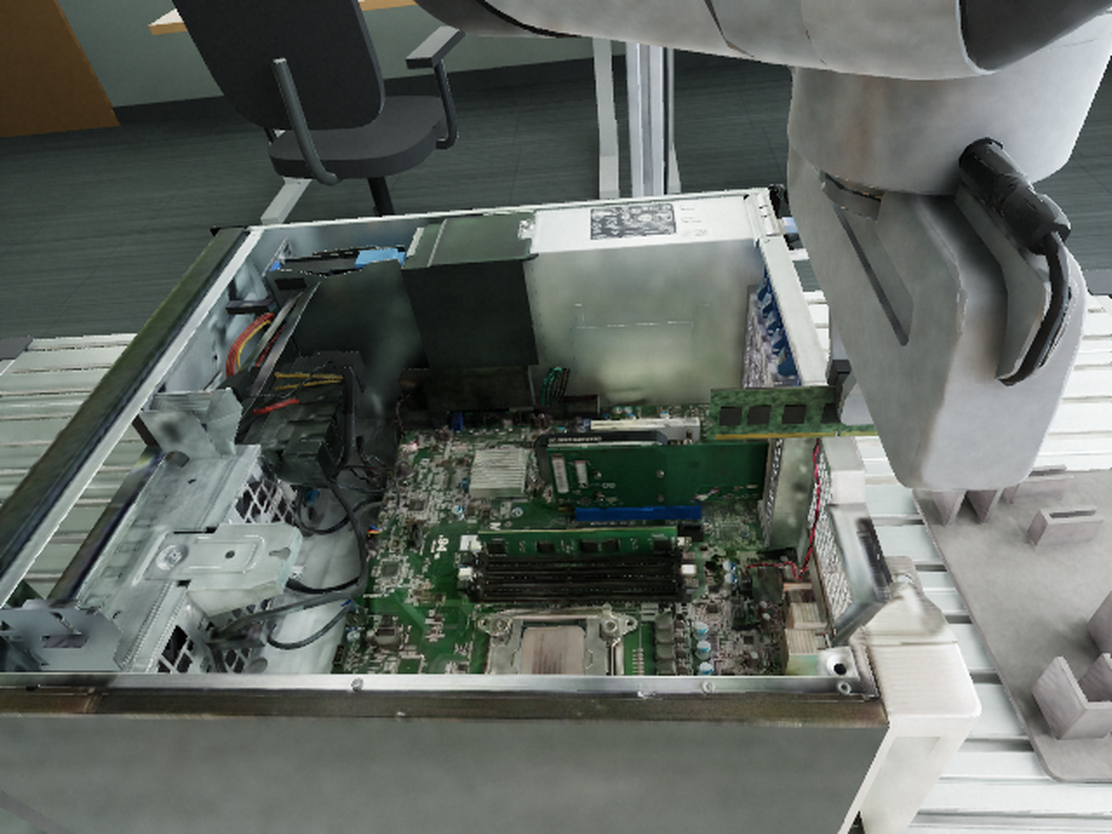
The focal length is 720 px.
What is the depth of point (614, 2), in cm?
15.3
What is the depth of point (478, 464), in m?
0.565
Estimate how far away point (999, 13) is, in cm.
11.5
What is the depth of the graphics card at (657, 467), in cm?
50.1
